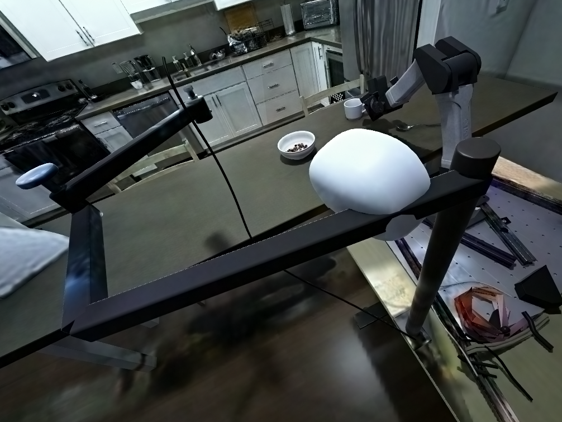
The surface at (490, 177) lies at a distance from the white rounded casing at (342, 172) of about 11.6 centimeters.
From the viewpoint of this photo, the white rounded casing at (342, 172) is 17.8 centimeters away.
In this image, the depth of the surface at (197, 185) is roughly 104.8 centimeters.
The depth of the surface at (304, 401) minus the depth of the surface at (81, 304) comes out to 95.2 centimeters.
